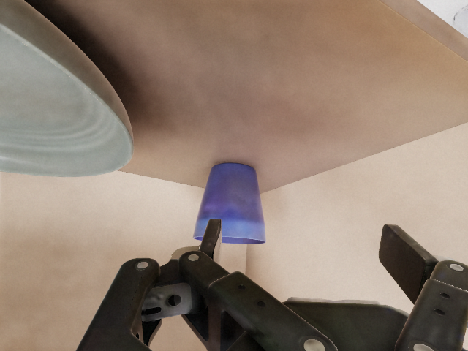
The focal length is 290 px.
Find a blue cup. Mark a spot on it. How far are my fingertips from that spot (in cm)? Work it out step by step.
Where the fingertips would meet: at (295, 226), depth ≈ 16.9 cm
Blue cup: at (234, 203), depth ≈ 27.9 cm
Forward = object depth − fingertip depth = 27.9 − 16.9 = 11.0 cm
Right of the fingertips ≈ -3.6 cm
Down from the fingertips ≈ -0.3 cm
Distance = √(forward² + right² + down²) = √(11.0² + (-3.6)² + (-0.3)²) = 11.6 cm
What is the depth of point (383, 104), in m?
0.187
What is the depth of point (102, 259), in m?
0.334
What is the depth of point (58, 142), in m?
0.259
